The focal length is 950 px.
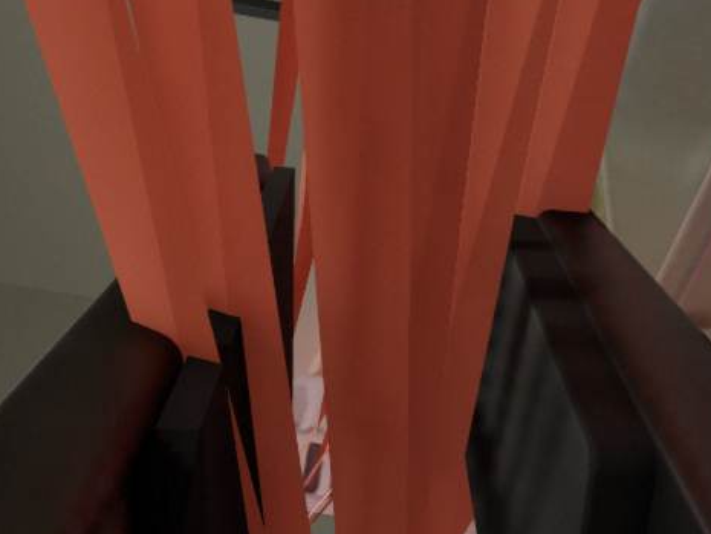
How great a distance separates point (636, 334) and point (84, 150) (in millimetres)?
31

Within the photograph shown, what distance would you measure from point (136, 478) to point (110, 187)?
1.3 centimetres

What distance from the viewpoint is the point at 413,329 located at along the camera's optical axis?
2.60 inches

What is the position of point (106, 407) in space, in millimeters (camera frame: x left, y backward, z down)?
(11, -43, 6)

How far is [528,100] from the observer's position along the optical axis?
6.1 cm

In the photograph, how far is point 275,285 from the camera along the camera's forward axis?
0.249ft

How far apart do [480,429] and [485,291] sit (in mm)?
16

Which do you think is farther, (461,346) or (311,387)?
(311,387)

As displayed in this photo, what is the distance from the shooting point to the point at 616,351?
0.05 meters

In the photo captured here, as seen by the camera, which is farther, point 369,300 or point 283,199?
point 283,199

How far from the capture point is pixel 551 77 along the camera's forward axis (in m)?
0.07

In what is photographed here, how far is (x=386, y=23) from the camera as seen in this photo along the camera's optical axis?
0.134 feet

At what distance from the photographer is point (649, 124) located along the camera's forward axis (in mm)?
624

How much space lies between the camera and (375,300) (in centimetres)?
5.3

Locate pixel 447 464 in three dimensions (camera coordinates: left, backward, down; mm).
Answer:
(-9, -89, 19)

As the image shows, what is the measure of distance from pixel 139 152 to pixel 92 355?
0.49 inches

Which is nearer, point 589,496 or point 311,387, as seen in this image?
point 589,496
